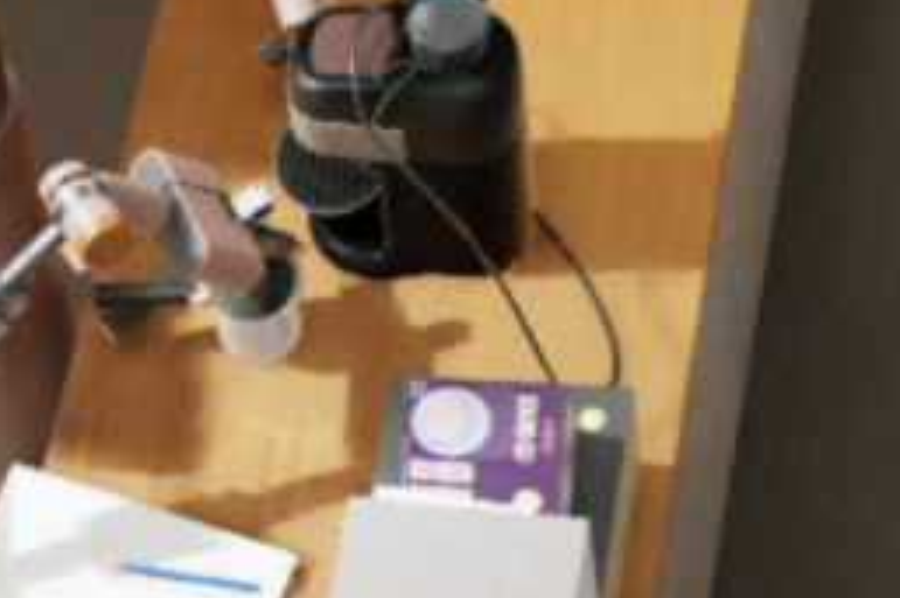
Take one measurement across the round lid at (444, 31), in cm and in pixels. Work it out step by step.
Physical span: about 7.4 cm
Edges: (410, 31), (489, 31)
Apparent span = 489 - 410 = 79 px
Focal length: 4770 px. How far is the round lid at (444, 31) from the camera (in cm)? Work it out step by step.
Distance = focal length * physical span / apparent span = 4770 * 7.4 / 79 = 446.8 cm
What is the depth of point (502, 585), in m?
3.847
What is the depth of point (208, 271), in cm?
444.6
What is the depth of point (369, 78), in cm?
451.8
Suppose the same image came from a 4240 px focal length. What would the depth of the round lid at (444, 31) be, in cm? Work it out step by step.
Distance = focal length * physical span / apparent span = 4240 * 7.4 / 79 = 397.2 cm
